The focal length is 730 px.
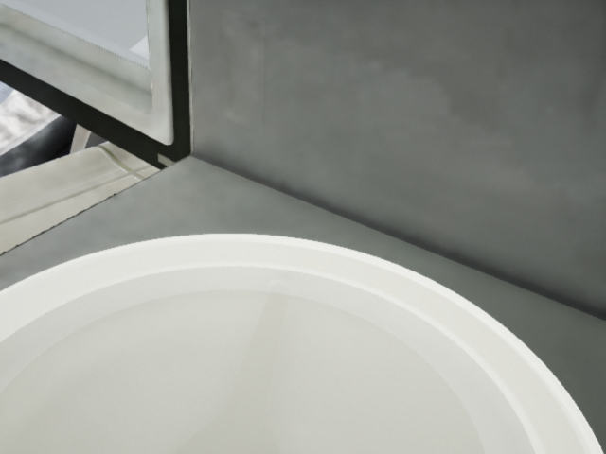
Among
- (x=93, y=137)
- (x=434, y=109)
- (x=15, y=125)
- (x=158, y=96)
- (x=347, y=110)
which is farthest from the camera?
(x=15, y=125)

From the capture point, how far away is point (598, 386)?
31.5cm

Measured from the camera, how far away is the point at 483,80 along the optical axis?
1.115ft

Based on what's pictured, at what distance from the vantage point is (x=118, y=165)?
564mm

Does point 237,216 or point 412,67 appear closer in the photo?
point 412,67

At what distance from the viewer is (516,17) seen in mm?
319

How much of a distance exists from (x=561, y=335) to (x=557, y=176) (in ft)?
0.246

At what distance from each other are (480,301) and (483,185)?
0.058 meters

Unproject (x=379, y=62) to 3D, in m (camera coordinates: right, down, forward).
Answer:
(0.039, -0.083, 0.367)

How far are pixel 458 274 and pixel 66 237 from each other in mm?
208

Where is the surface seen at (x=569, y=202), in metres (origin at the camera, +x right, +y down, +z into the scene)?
(0.126, -0.011, 0.342)

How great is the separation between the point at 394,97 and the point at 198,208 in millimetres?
129

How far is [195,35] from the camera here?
0.429m

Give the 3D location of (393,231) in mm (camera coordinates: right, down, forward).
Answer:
(51, 2, 408)

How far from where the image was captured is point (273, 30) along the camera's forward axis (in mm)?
396

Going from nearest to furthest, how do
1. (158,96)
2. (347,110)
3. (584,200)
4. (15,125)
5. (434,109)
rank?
(584,200) → (434,109) → (347,110) → (158,96) → (15,125)

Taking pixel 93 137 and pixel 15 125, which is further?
pixel 15 125

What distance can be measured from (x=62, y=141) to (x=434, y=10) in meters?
1.175

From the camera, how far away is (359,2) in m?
0.359

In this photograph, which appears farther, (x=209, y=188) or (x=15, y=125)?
(x=15, y=125)

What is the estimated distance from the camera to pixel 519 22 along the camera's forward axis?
319mm

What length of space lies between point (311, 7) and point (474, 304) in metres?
0.173

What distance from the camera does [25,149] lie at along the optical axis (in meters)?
1.353
